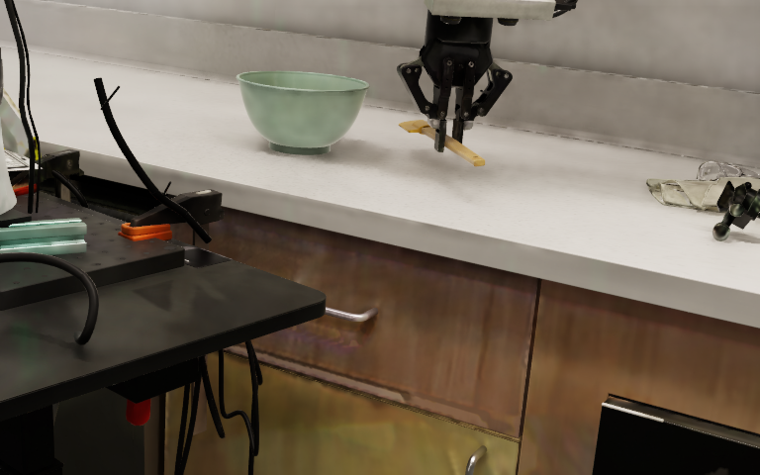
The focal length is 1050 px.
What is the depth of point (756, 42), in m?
1.448
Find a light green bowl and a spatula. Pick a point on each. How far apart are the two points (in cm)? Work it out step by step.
Light green bowl: pixel (289, 103), depth ~ 124.8 cm
Spatula: pixel (451, 142), depth ~ 119.6 cm
Offset across the image ~ 19.6 cm
Depth offset = 124.8 - 119.6 = 5.2 cm
Straight-line distance = sqrt(offset across the image**2 + depth offset**2) = sqrt(19.6**2 + 5.2**2) = 20.3 cm
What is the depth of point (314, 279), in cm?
113.8
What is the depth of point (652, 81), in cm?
151.2
